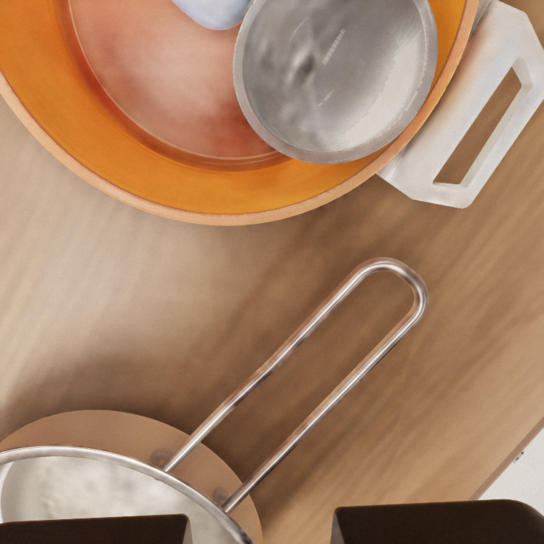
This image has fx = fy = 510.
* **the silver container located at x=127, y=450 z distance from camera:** 0.121 m
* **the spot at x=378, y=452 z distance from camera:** 0.166 m
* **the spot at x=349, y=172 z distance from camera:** 0.097 m
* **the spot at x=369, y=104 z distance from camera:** 0.101 m
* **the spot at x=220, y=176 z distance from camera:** 0.120 m
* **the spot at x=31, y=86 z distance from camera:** 0.093 m
